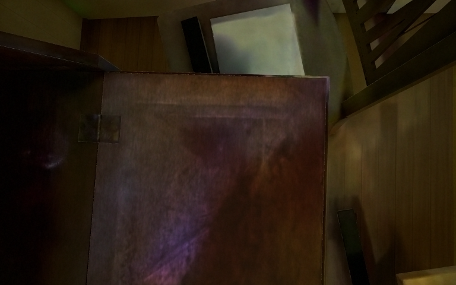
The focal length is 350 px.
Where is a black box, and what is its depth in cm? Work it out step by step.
Location: (203, 62)
Edge pixels: (187, 48), (205, 44)
Size in pixels = √((205 − 187)² + (48 − 44)²) = 18 px
Physical size ≈ 4.4 cm
Depth = focal length × physical size / size in pixels = 350 × 4.4 / 18 = 85.6 cm
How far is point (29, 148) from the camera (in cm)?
54.0
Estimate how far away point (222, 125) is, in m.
0.513
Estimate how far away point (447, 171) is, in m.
1.212
